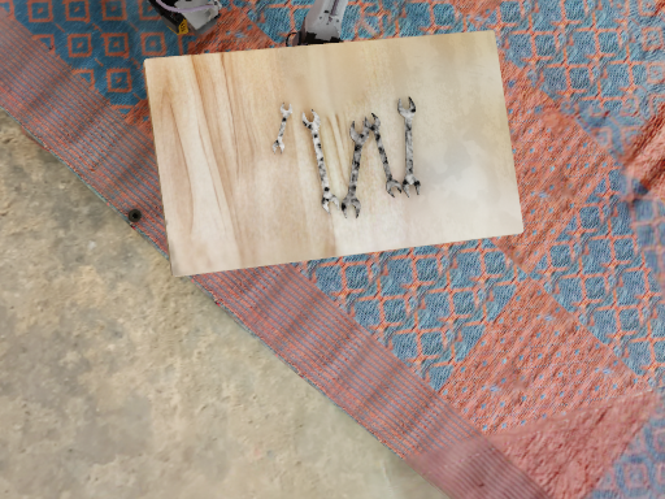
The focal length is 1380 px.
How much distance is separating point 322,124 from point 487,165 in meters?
0.313

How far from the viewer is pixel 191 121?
235.2cm

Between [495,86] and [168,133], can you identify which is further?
[495,86]

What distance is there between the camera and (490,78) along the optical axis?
2500 mm

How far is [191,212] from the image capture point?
7.669ft

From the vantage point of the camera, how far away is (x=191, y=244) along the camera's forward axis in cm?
233.3

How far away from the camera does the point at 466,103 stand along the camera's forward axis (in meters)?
2.484

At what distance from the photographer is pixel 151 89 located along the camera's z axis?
2339 millimetres

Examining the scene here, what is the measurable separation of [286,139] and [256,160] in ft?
0.214

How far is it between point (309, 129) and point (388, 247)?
24.9 cm

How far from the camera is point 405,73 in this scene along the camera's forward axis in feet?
8.068

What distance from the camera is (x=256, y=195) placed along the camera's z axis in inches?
93.28

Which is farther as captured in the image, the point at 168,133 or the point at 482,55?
the point at 482,55

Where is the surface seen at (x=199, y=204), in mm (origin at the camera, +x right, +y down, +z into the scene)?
(-226, -76, 2342)

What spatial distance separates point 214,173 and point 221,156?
32mm

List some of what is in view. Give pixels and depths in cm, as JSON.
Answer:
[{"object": "light wooden table", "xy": [216, 98], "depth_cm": 236.6}, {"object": "long silver wrench", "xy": [348, 199], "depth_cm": 240.4}]

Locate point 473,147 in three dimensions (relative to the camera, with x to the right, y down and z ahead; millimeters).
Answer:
(253, -183, 2480)
